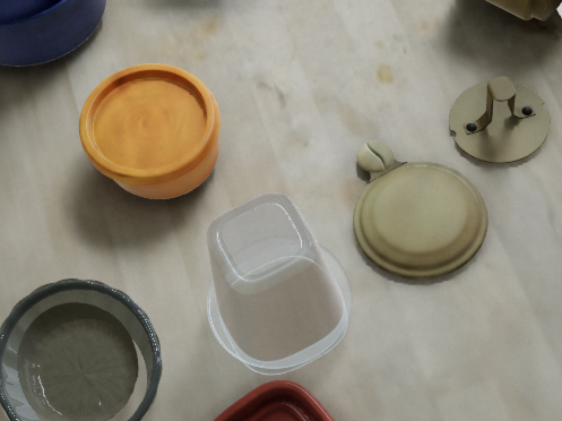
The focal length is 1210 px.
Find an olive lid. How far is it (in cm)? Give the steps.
Position in the image: (483, 117)
Opposite edges: (453, 139), (543, 103)
Apparent span = √((543 - 453)² + (139 - 103)²) = 97 px
Real span ≈ 5.8 cm
Distance = focal length × real span / apparent span = 1210 × 5.8 / 97 = 72.4 cm
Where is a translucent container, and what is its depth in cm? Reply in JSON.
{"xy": [257, 308], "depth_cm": 58.0}
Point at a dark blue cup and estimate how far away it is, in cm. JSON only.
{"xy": [53, 35], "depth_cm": 71.6}
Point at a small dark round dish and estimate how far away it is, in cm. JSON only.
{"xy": [88, 338], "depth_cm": 64.1}
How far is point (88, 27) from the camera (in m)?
0.737
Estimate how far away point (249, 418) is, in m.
0.616
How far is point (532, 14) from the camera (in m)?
0.709
